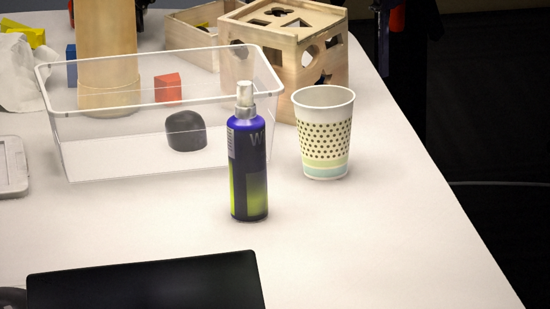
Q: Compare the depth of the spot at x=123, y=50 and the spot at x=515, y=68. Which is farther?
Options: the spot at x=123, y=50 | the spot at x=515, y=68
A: the spot at x=515, y=68
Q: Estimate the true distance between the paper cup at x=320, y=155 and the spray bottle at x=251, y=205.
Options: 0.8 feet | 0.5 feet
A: 0.5 feet
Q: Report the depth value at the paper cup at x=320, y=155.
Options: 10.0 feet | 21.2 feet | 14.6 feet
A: 10.0 feet
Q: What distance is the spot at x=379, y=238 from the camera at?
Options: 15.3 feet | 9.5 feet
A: 9.5 feet
